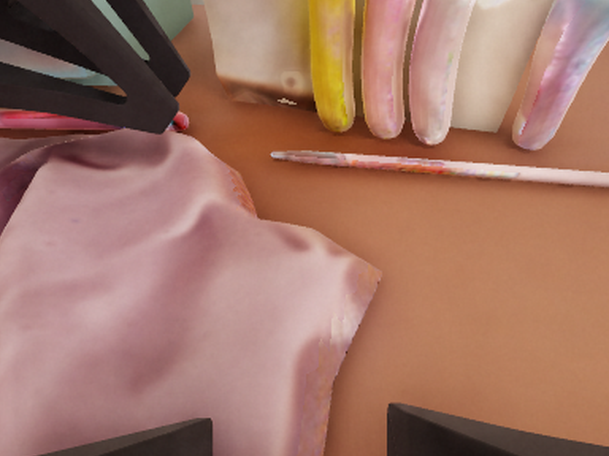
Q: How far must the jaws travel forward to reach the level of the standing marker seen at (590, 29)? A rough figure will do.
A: 6 cm
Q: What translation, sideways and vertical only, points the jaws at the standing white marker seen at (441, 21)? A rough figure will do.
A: 5 cm to the right; 12 cm up
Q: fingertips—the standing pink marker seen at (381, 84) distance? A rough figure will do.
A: 14 cm
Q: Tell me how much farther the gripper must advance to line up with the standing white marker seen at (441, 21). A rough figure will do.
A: 6 cm
